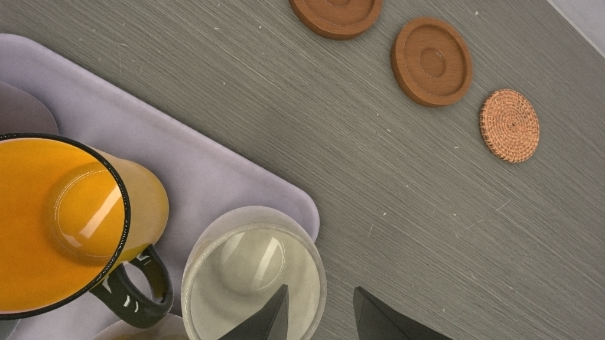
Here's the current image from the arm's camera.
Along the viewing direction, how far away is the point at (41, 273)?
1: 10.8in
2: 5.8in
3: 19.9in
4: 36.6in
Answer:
2
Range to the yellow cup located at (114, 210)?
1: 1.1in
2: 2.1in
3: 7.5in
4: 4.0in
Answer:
3
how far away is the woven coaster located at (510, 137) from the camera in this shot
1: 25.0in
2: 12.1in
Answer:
2
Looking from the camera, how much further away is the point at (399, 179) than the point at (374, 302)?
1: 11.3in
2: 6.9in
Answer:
2
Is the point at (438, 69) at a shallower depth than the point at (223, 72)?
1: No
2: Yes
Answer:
1
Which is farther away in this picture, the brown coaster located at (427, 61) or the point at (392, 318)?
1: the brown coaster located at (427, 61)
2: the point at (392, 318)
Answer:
1
